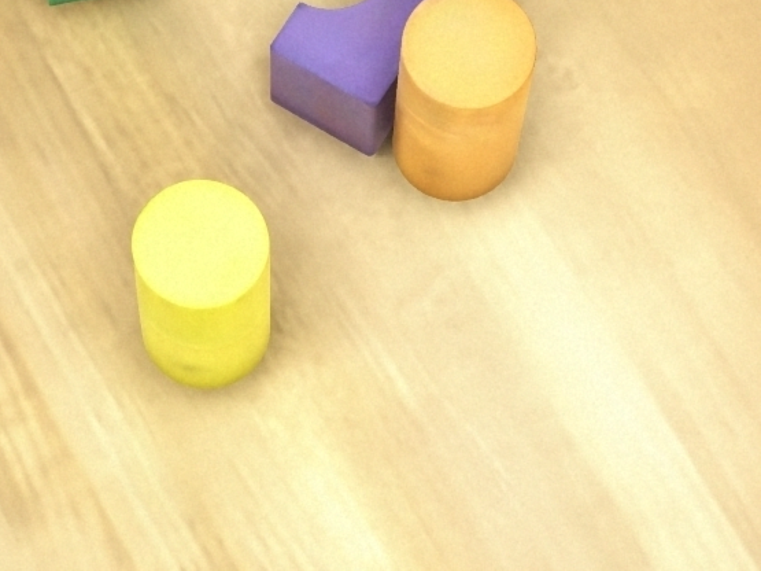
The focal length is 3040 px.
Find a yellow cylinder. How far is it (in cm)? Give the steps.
Pixel: (200, 298)
Opposite edges: (135, 284), (269, 284)
Size in pixels = 269 - 135 = 134 px
Actual size ~ 3.7 cm
Depth = focal length * actual size / size in pixels = 3040 * 3.7 / 134 = 83.9 cm
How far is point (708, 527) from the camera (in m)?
0.888
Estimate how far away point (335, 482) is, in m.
0.893
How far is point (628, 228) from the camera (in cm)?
92.1
